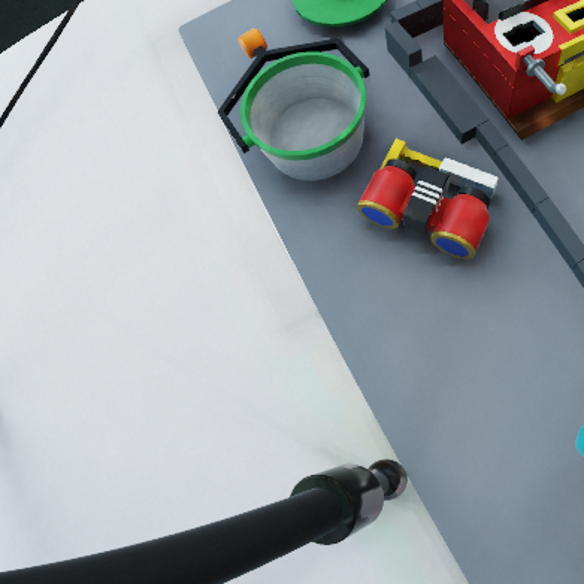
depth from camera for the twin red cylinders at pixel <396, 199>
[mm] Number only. 227
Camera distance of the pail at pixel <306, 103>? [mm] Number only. 270
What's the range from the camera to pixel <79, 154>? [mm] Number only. 304
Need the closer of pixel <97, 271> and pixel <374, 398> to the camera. pixel <374, 398>
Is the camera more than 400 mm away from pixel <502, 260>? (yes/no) No
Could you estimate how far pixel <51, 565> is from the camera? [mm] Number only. 87
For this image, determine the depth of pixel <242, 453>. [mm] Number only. 233
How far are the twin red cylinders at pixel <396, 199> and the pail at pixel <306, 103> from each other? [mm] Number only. 79
